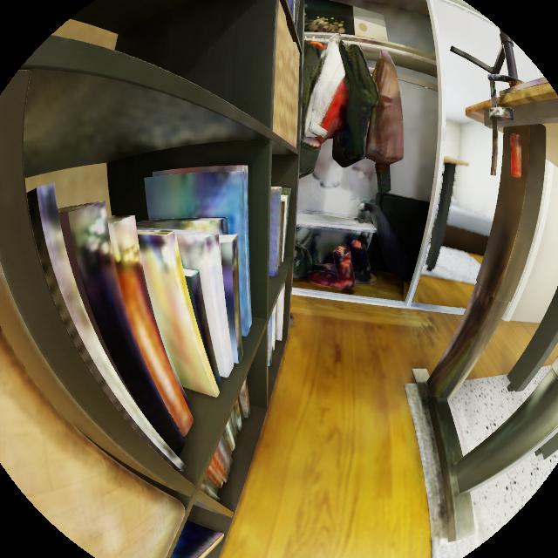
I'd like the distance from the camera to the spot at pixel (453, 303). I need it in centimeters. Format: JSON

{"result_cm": 113.3}

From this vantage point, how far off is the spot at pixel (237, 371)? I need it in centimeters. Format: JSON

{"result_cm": 33.6}

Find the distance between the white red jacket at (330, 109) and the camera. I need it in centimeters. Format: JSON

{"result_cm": 90.2}

